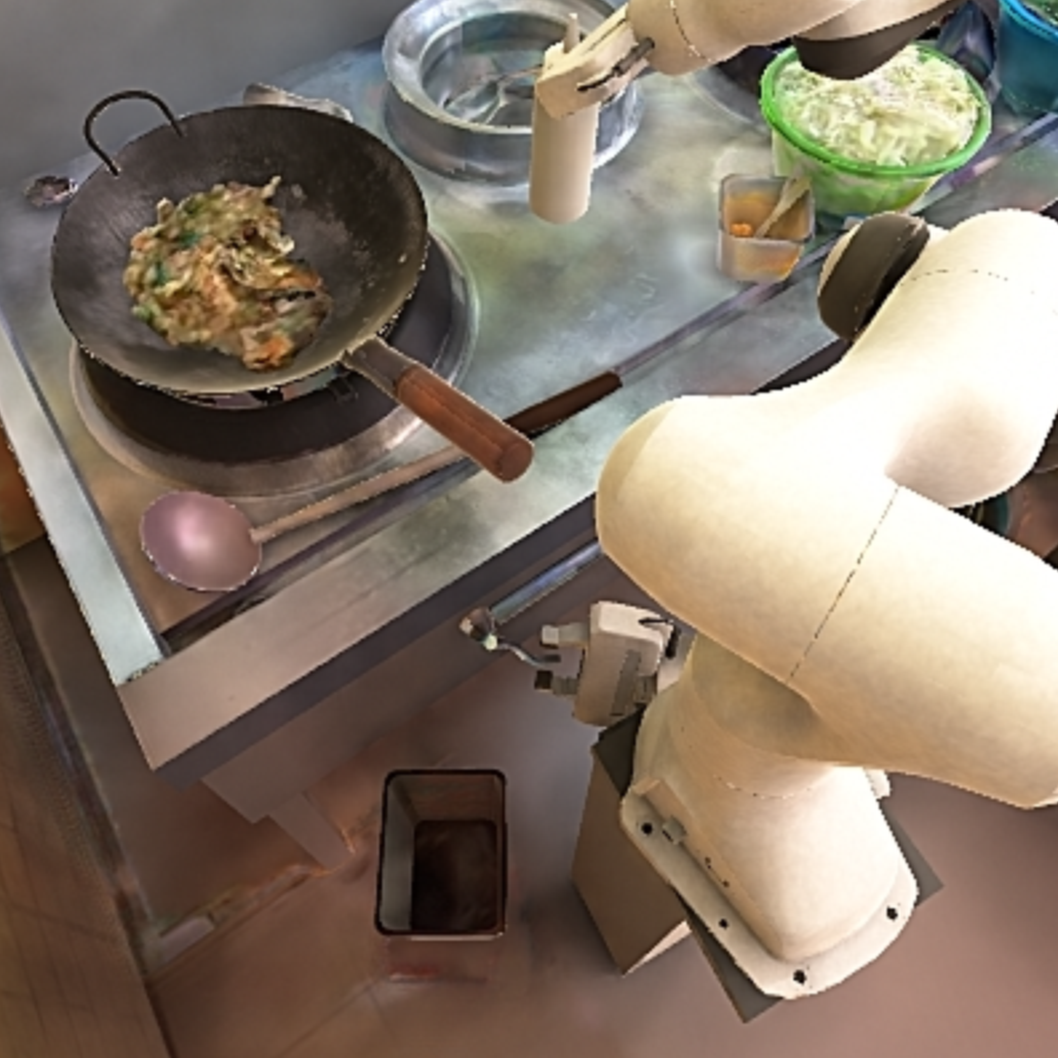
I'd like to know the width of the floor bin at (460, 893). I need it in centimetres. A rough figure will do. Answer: ~16 cm
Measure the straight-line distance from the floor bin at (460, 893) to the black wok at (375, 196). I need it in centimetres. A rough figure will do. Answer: ~97 cm
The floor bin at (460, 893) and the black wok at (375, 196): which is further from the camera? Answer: the floor bin
